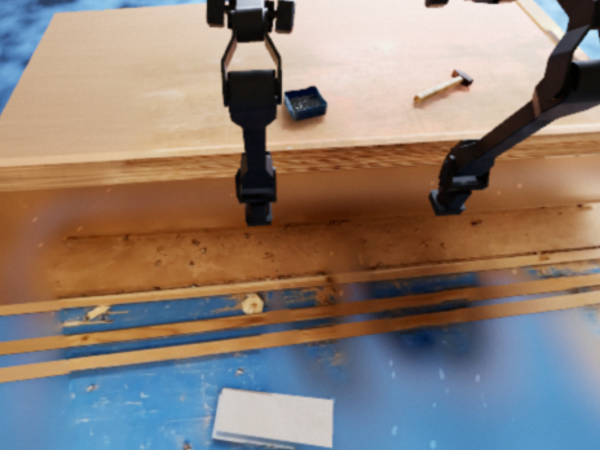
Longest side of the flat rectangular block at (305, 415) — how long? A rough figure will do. 12 inches.
